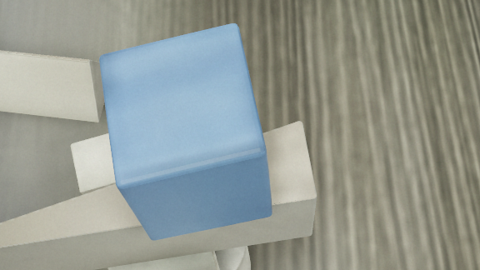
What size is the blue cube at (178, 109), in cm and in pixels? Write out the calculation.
True size ≈ 4.1 cm
Edge pixels: (164, 39), (204, 230)
Size in pixels = sqrt((204 - 164)^2 + (230 - 39)^2) = 195 px
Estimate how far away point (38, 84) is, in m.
0.231
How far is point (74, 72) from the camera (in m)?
0.224
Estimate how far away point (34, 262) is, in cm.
15.6
